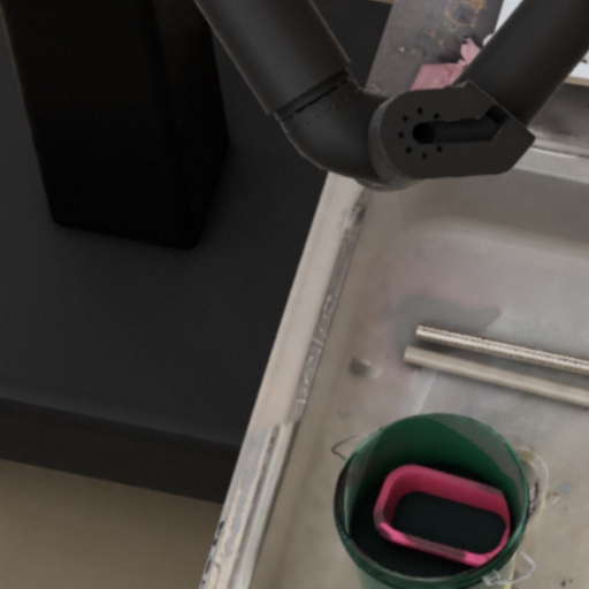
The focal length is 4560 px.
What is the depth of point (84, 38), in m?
4.52
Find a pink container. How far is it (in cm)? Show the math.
Position in the image: (452, 491)
Endpoints: (379, 495), (509, 534)
Size in pixels = sqrt((509 - 379)^2 + (534 - 495)^2) = 136 px
Actual size ≈ 12.5 cm
Distance = focal length * actual size / size in pixels = 4560 * 12.5 / 136 = 419.1 cm
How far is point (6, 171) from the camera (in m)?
4.92
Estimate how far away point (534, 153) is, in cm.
439.5
